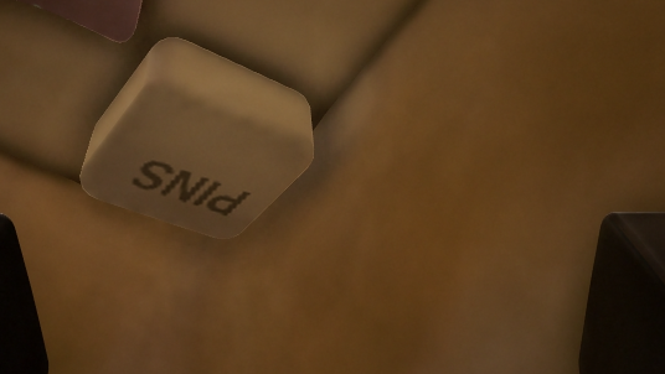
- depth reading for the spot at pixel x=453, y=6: 137 millimetres
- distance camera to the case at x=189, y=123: 138 millimetres
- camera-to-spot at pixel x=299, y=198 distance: 163 millimetres
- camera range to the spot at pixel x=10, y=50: 147 millimetres
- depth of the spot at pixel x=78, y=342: 150 millimetres
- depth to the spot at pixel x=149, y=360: 155 millimetres
